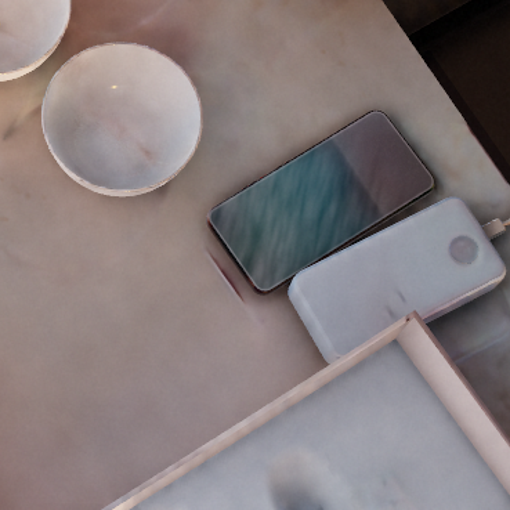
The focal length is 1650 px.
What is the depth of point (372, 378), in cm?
112.5
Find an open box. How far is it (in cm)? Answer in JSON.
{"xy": [474, 420], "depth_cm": 108.4}
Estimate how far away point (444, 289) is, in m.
1.188
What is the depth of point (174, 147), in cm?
124.7
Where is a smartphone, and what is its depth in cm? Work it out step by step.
Location: (329, 183)
Edge pixels: (229, 258), (409, 145)
Span in pixels = sqrt((409 - 229)^2 + (258 - 145)^2) = 213 px
True span: about 16.6 cm
Distance = focal length * true span / span in pixels = 1650 * 16.6 / 213 = 128.6 cm
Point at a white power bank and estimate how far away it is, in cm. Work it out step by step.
Location: (458, 270)
Edge pixels: (305, 326), (486, 236)
Span in pixels = sqrt((486 - 305)^2 + (326 - 236)^2) = 202 px
True span: about 14.9 cm
Distance = focal length * true span / span in pixels = 1650 * 14.9 / 202 = 121.7 cm
